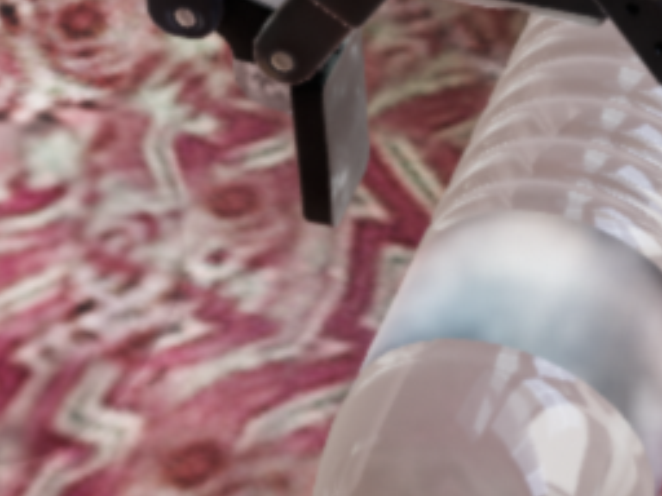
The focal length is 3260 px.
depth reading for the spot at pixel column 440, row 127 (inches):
28.3
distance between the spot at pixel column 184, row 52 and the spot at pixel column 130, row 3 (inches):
0.8
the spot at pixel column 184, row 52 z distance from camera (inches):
28.9
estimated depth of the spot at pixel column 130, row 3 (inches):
29.4
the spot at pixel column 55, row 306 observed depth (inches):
26.2
